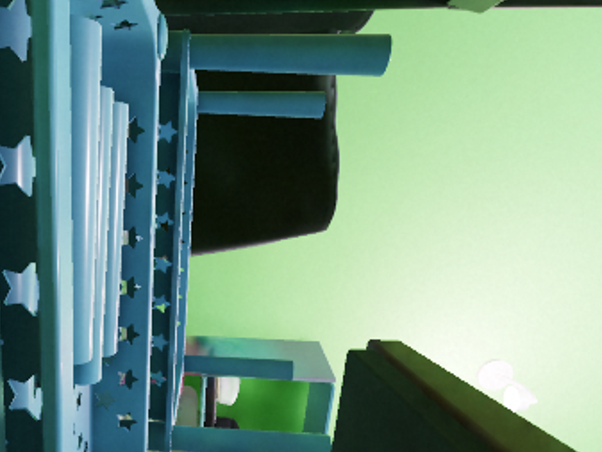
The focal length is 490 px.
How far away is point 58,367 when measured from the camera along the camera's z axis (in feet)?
0.306

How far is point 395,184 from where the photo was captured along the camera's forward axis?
54.95 inches

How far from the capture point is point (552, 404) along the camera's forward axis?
156.4 cm

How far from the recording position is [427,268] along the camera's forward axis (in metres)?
1.442

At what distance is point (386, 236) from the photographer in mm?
1410

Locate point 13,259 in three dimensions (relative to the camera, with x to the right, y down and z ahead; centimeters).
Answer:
(-6.8, 0.8, 10.2)

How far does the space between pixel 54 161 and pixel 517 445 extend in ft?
0.290

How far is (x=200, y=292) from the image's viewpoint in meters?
1.336

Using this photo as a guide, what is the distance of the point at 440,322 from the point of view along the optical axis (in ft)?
4.823

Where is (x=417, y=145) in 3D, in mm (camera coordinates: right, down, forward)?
(244, -166, 1392)

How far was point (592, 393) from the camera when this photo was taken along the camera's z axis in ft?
5.175

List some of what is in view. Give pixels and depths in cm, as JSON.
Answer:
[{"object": "long blue tube", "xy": [317, 106], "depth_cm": 48.6}]

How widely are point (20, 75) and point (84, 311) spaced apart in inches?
4.32
